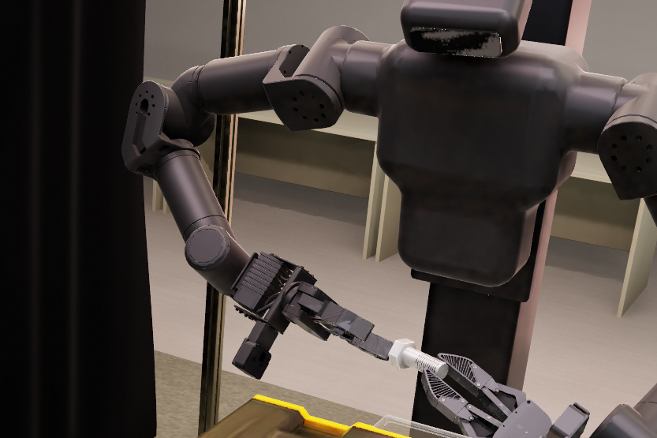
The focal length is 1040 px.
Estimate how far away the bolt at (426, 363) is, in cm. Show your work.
Real span ≈ 6.6 cm
Edges: (402, 353), (447, 373)
Span in pixels = sqrt((447 - 402)^2 + (373 - 353)^2) = 49 px
Depth = focal length * real span / span in pixels = 1040 * 6.6 / 49 = 140.1 cm
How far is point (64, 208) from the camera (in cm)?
248.5
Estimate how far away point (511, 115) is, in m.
1.323
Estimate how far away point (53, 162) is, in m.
2.423
